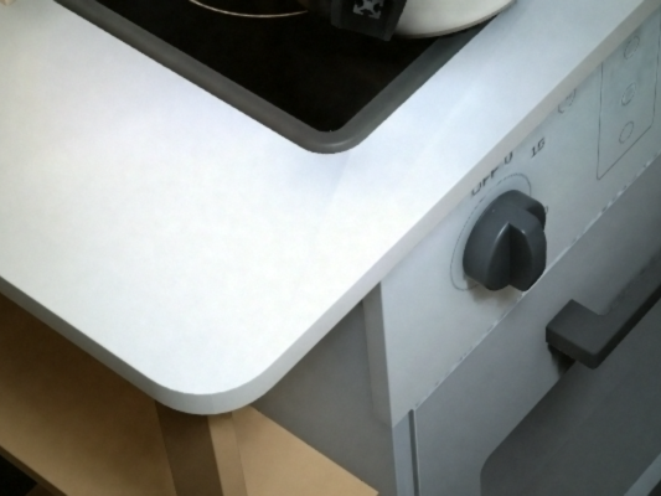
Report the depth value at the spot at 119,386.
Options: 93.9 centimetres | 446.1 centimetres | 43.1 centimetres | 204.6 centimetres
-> 93.9 centimetres
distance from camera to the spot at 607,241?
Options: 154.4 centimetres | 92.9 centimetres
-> 92.9 centimetres
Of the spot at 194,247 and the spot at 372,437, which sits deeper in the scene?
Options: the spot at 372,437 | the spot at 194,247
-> the spot at 372,437
